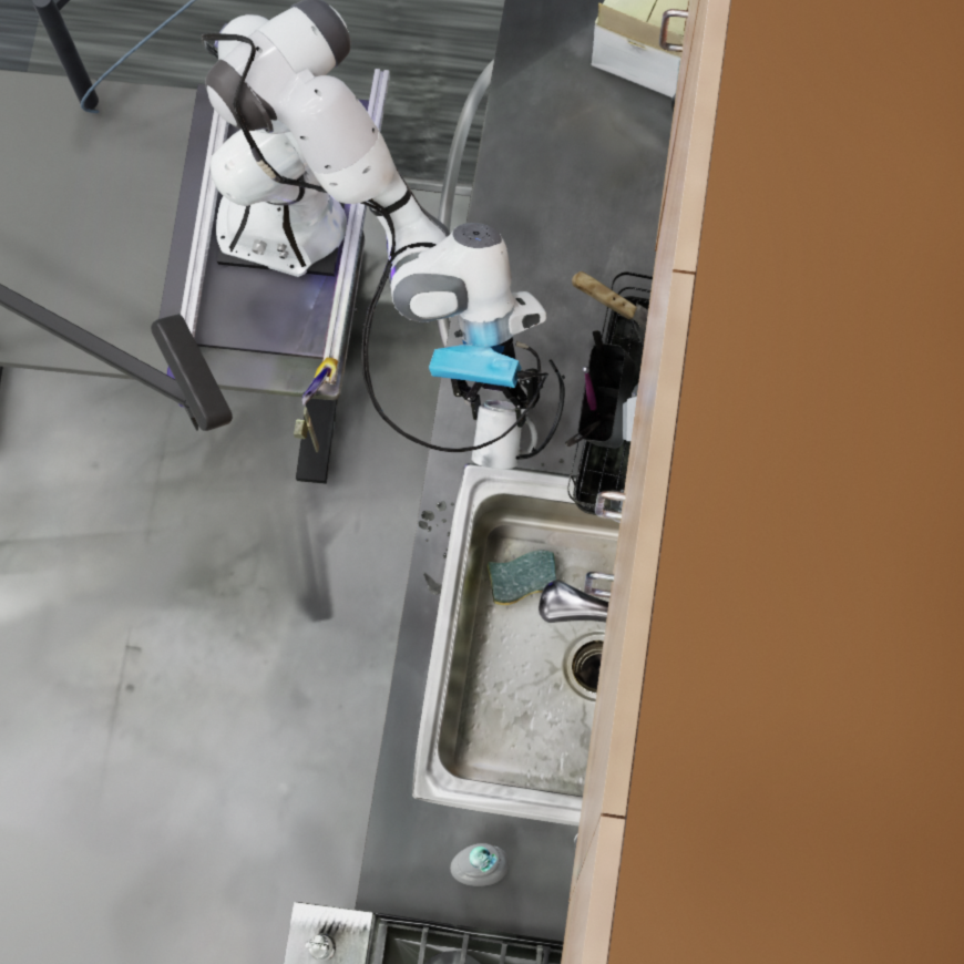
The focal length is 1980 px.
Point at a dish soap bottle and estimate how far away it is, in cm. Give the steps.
Position in the image: (468, 870)
Endpoints: (451, 864), (509, 864)
Apparent span = 509 − 451 = 58 px
Physical span ≈ 8.7 cm
Distance from the camera = focal length × physical span / apparent span = 1980 × 8.7 / 58 = 297.0 cm
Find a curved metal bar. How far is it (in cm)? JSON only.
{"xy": [467, 118], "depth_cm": 349.5}
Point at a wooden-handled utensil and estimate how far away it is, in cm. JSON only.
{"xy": [629, 311], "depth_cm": 316.9}
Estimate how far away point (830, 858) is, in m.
1.52
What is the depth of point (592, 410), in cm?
316.3
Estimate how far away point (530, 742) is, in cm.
325.6
